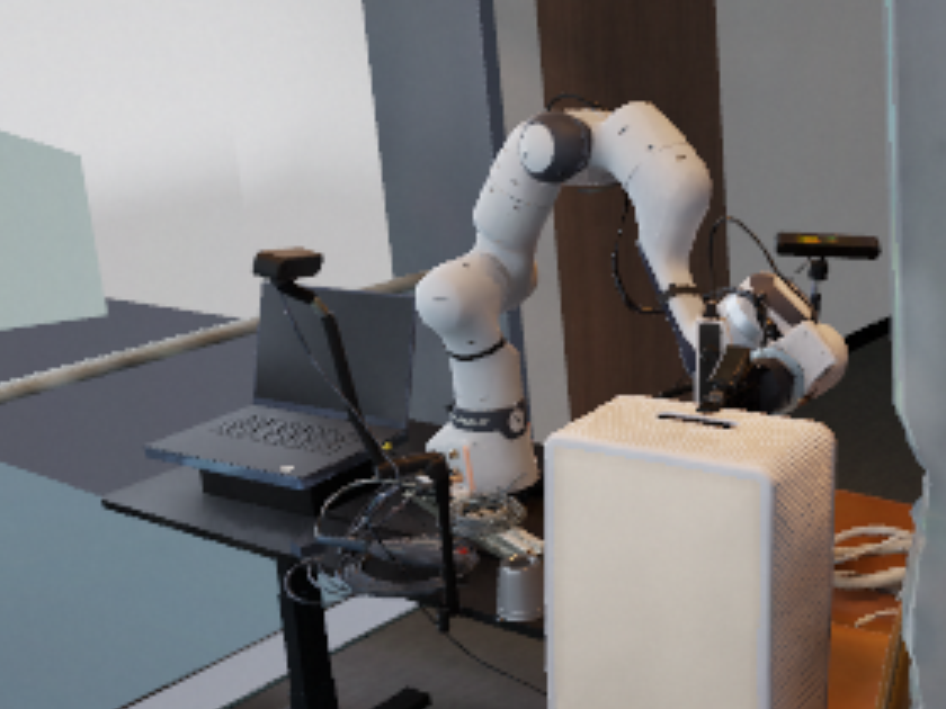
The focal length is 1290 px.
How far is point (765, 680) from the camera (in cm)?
133.0
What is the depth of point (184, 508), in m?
2.30
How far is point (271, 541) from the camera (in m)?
2.13
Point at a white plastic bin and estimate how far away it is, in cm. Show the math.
Location: (687, 649)
Edges: (544, 594), (831, 594)
Apparent span = 831 - 544 = 287 px
Physical span: about 31.7 cm
Distance = focal length * physical span / apparent span = 1290 * 31.7 / 287 = 142.5 cm
